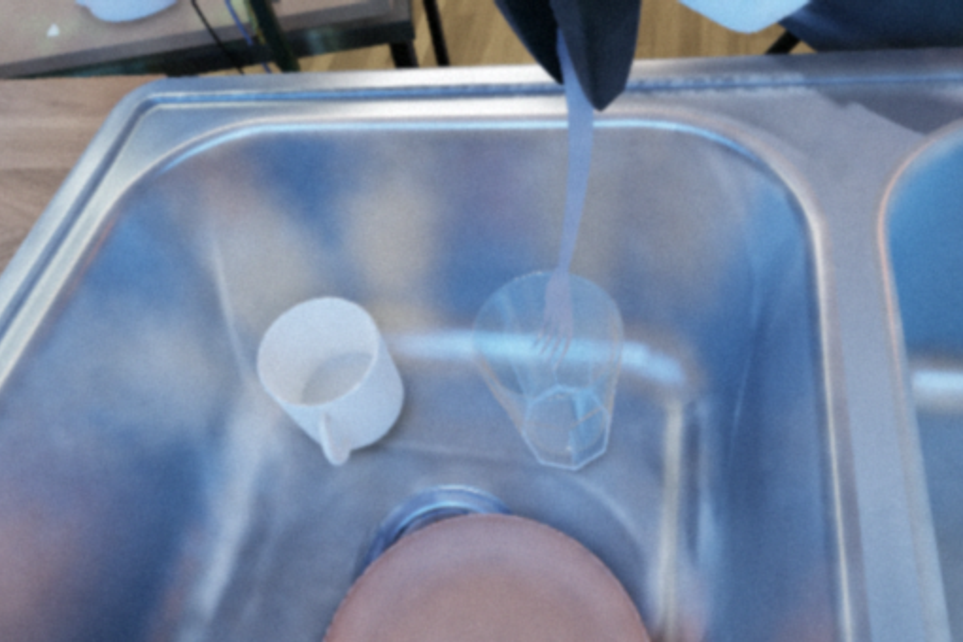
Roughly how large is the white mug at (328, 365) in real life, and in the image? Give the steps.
Physical span ~ 10.8 cm
Edges: (282, 315), (388, 430)
Apparent span = sqrt((388 - 282)**2 + (430 - 315)**2) = 156 px
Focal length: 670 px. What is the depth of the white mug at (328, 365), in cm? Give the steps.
Distance from the camera = focal length * physical span / apparent span = 670 * 10.8 / 156 = 46.4 cm
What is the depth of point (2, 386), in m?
0.323
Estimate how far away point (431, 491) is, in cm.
46.5
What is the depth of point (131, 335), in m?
0.391
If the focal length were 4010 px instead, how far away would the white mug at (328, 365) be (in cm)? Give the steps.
Distance from the camera = focal length * physical span / apparent span = 4010 * 10.8 / 156 = 277.6 cm
